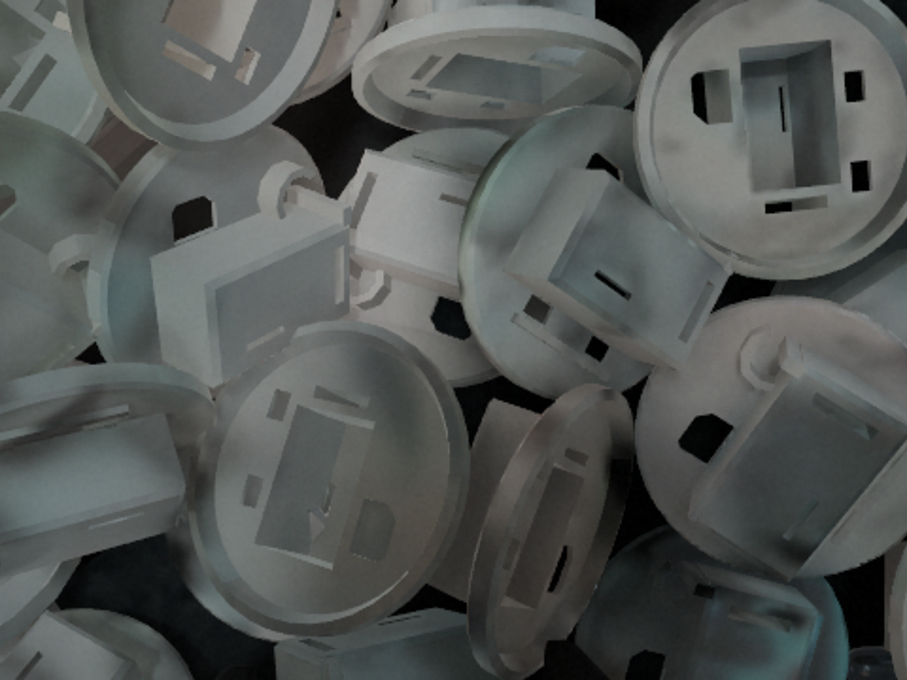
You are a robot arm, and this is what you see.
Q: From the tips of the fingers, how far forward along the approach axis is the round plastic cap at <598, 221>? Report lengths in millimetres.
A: 7
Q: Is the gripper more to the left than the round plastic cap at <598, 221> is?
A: Yes.
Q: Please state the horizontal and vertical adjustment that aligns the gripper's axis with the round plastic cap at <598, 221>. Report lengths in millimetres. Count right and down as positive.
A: (20, -53)
